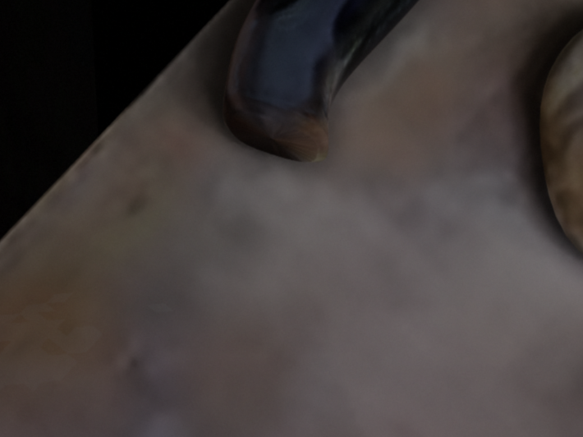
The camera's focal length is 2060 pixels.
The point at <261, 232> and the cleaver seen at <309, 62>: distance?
Straight line: 4.2 cm.

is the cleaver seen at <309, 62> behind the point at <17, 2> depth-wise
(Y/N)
N

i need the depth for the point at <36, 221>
The camera is 49.1 cm from the point at <36, 221>.

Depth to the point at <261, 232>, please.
It's 49.4 cm away.

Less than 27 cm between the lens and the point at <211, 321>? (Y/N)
N

